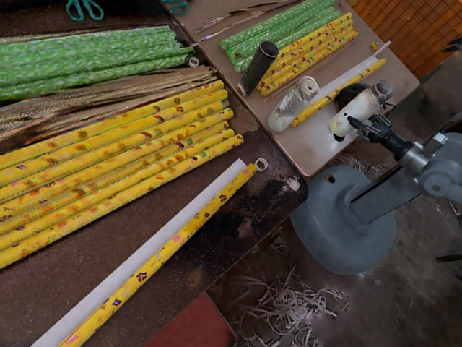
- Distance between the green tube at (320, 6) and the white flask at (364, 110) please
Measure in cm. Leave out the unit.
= 69.6
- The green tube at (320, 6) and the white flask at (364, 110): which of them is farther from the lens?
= green tube
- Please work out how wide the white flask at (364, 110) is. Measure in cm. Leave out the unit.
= 7.0
